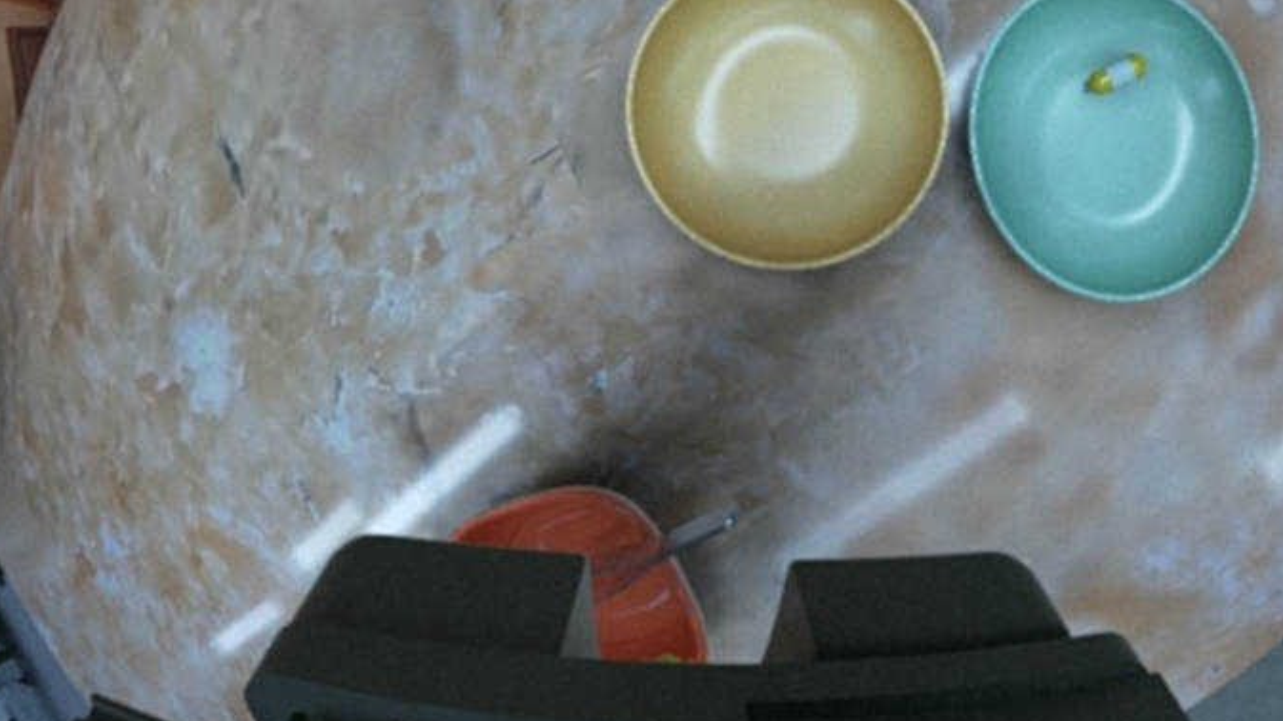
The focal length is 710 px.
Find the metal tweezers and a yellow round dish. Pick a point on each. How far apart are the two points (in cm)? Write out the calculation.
Metal tweezers: at (654, 554), depth ≈ 20.5 cm
Yellow round dish: at (736, 79), depth ≈ 21.9 cm
Offset across the image ≈ 15.0 cm
Depth offset = 21.9 - 20.5 = 1.4 cm
Distance = sqrt(offset across the image^2 + depth offset^2) = sqrt(15.0^2 + 1.4^2) = 15.1 cm
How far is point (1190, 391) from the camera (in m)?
0.20
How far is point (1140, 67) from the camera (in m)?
0.18
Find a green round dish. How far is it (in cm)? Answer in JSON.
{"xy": [1163, 220], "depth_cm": 18.9}
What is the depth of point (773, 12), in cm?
21.0
